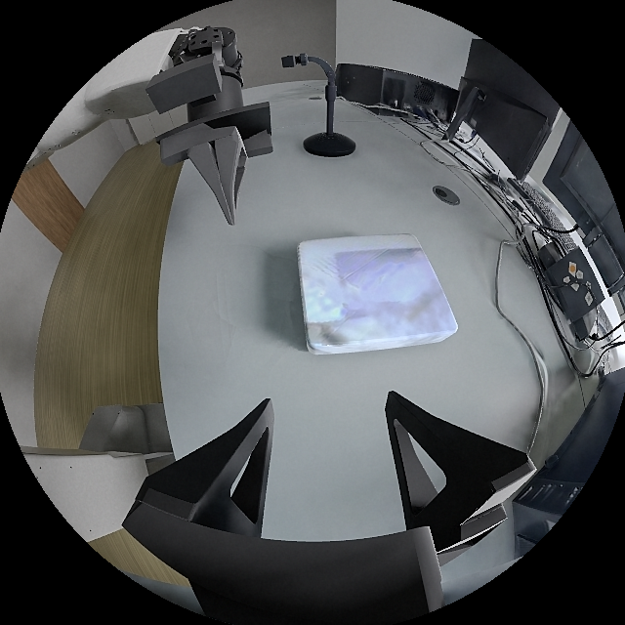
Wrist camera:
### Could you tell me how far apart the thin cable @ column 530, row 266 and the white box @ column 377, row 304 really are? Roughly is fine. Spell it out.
thirty-four centimetres

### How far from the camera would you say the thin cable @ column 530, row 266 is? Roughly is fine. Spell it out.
twenty-five centimetres

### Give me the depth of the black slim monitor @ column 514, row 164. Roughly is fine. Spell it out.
twenty-five centimetres

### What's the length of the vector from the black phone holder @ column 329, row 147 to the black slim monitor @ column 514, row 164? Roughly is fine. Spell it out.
forty centimetres

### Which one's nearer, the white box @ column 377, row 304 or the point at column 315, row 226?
the white box @ column 377, row 304

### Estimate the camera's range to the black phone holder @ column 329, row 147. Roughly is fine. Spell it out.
thirty-five centimetres

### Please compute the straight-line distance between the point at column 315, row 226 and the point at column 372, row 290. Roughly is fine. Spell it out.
fourteen centimetres

